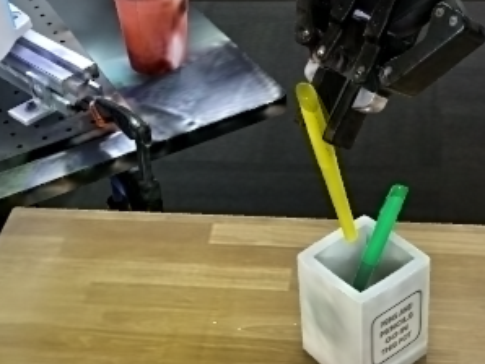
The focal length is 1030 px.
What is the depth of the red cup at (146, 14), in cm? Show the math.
Real size ≈ 7.1 cm
Opposite edges: (119, 14), (187, 14)
Size in pixels = 187 − 119 = 68 px
Distance = focal length × real size / size in pixels = 1030 × 7.1 / 68 = 107.5 cm
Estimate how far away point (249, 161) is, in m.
2.253
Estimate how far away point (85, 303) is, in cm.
85.0
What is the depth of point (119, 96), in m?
1.057
